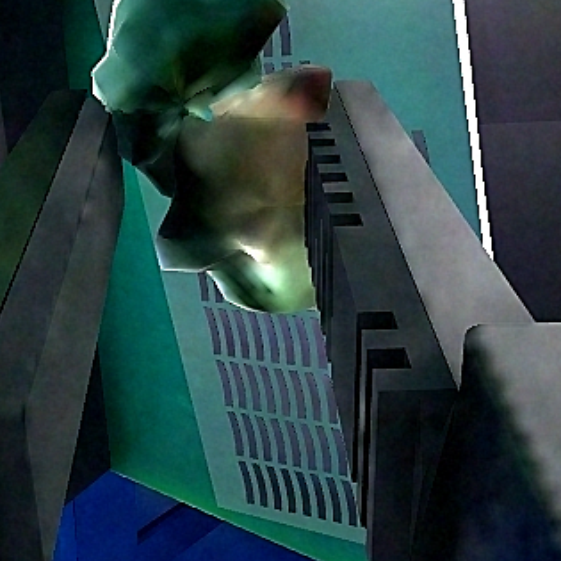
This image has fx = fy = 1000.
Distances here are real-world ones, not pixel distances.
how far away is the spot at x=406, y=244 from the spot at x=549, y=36 approximately 158 millimeters
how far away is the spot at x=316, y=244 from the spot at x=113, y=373 approximately 255 millimeters
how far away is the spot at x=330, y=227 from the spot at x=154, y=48 approximately 30 millimeters
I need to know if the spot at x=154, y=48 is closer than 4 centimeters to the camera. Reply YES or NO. NO
